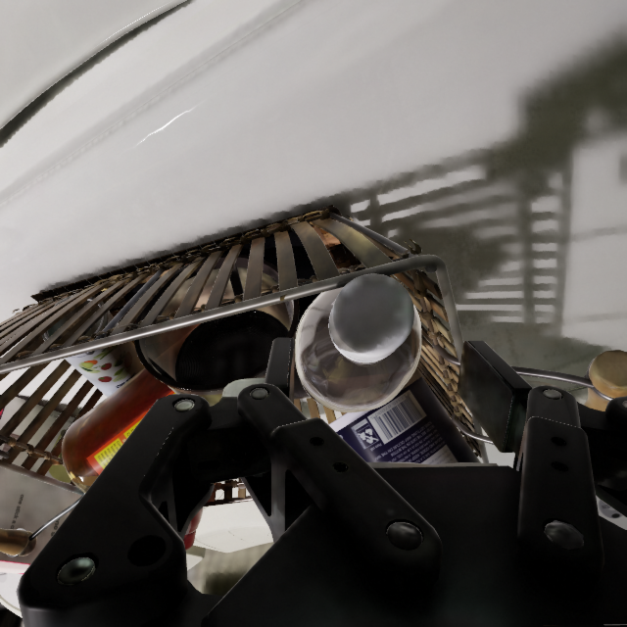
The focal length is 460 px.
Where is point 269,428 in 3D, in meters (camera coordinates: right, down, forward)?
(-0.010, 0.025, 0.102)

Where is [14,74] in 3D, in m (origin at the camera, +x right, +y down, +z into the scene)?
(-0.155, -0.123, 0.238)

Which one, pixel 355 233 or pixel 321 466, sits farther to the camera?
pixel 355 233

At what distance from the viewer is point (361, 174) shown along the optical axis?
0.840ft

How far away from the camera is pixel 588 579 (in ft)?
0.221

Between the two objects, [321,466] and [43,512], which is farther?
[43,512]

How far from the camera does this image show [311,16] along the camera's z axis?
7.76 inches

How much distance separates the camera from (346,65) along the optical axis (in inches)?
8.13

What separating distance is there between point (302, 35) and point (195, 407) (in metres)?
0.170

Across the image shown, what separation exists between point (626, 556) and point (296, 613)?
0.181 feet

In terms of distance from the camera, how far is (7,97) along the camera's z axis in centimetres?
24.5

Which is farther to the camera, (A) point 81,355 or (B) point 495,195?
(A) point 81,355

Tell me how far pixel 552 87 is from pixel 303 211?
0.140 m

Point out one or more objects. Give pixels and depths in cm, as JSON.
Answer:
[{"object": "basket", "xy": [343, 238], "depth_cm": 21.5}]

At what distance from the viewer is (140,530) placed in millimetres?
75

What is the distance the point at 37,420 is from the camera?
0.343 metres

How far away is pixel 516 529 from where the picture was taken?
0.262 ft

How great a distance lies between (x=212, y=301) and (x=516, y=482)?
0.147 meters
